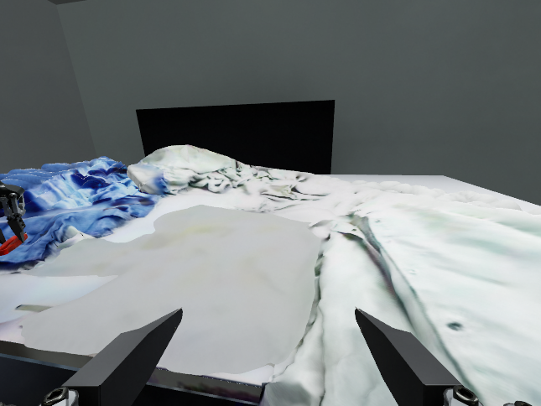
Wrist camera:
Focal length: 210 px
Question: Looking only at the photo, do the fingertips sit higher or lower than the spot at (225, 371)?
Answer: In the photo, the fingertips appear higher than the spot at (225, 371).

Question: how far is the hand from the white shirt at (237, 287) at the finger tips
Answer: The gap between the jaw tips and the white shirt at (237, 287) is about 26.7cm.

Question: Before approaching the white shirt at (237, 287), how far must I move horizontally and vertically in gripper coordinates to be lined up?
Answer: To center the white shirt at (237, 287) on the tool axis, the gripper moves 6.3cm left and 10.0cm down.

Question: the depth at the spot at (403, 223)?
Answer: The spot at (403, 223) has a depth from the camera of 46.9cm.

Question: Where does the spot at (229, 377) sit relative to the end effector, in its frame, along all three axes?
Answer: For the jaws to reach the spot at (229, 377), they need to travel 5.4cm left, 16.4cm down and 12.5cm forward.

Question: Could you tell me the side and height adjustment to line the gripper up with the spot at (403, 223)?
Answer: Getting the TCP in line with the spot at (403, 223) takes 29.4cm right and 0.4cm up.

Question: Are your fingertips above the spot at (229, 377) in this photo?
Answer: Yes.

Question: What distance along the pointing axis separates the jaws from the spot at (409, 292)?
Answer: Only counting the approach direction, the spot at (409, 292) is forward of the fingertip plane by 14.2cm.

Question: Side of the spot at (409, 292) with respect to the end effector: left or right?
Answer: Relative to my fingers, the spot at (409, 292) is on my right.

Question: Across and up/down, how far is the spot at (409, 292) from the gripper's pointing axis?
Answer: The alignment correction needed for the spot at (409, 292) in the gripper's own frame is 18.6cm right and 6.3cm down.

